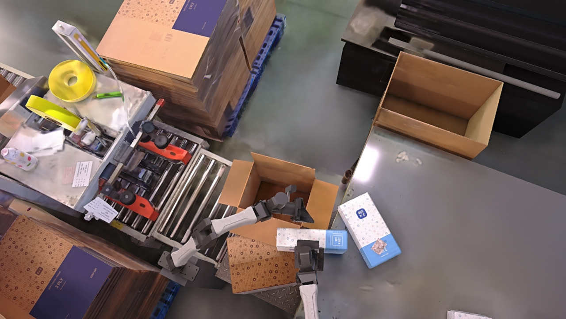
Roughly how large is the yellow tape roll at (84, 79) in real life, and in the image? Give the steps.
True span ≈ 25.2 cm
Opposite edges: (51, 70), (92, 91)
Span in pixels = sqrt((92 - 51)^2 + (91 - 70)^2) = 46 px
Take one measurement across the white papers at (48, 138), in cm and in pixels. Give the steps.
True span ≈ 16.7 cm
Opposite edges: (32, 143), (64, 135)
Span in pixels = sqrt((64 - 32)^2 + (143 - 135)^2) = 33 px
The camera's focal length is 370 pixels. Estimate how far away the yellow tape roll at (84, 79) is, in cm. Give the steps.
Distance from the camera = focal length * true span / span in pixels = 370 * 25.2 / 46 = 202.7 cm
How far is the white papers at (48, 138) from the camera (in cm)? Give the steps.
Distance from the camera = focal length * true span / span in pixels = 370 * 16.7 / 33 = 187.2 cm
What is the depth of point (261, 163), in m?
1.92
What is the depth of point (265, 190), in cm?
220.9
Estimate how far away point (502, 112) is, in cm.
249.9
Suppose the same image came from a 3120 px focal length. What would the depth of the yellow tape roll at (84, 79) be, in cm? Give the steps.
Distance from the camera = focal length * true span / span in pixels = 3120 * 25.2 / 46 = 1709.2 cm
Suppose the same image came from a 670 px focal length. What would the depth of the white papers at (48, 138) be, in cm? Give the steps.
Distance from the camera = focal length * true span / span in pixels = 670 * 16.7 / 33 = 339.1 cm
